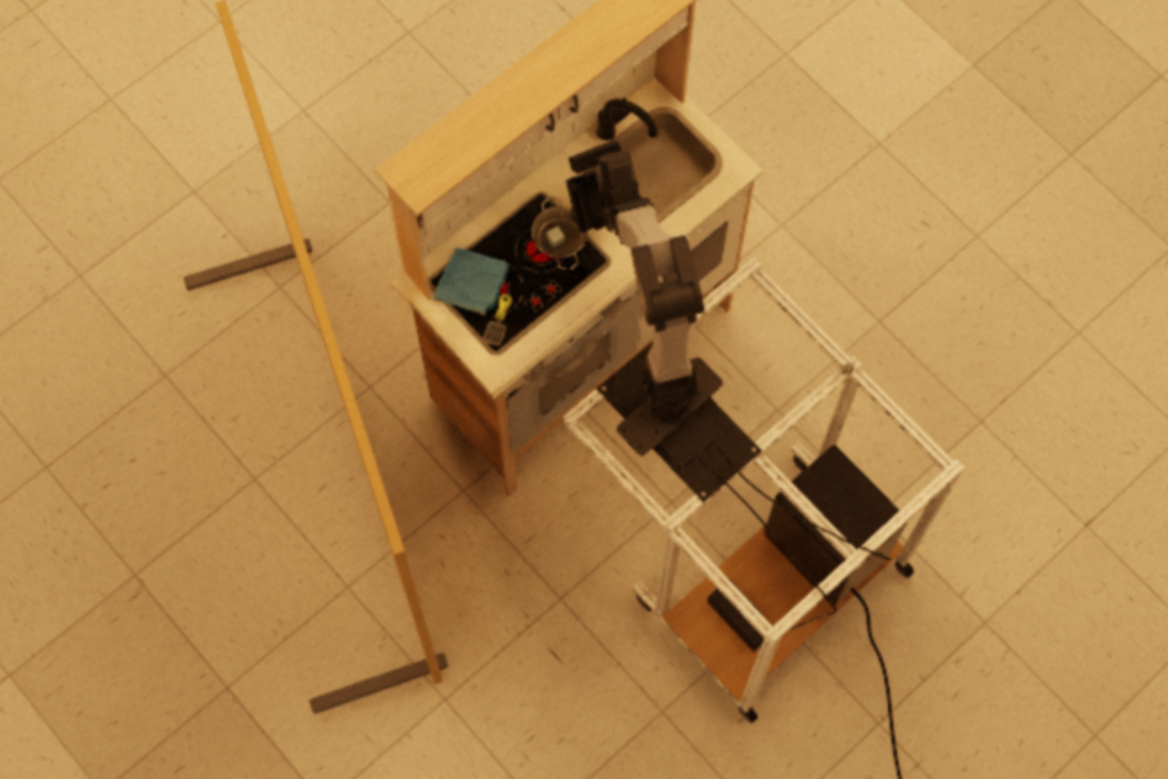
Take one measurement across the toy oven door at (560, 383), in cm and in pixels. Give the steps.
Real span ~ 32.6 cm
Endpoints: (508, 427), (638, 318)
Span in the image = sqrt((638 - 508)**2 + (427 - 318)**2) = 170 px
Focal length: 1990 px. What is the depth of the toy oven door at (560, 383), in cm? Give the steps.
Distance = focal length * real span / span in the image = 1990 * 32.6 / 170 = 381.6 cm
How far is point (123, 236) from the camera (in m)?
4.328
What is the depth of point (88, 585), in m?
4.020
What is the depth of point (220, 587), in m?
4.026
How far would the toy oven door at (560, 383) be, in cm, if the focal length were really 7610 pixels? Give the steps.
Distance = focal length * real span / span in the image = 7610 * 32.6 / 170 = 1459.3 cm
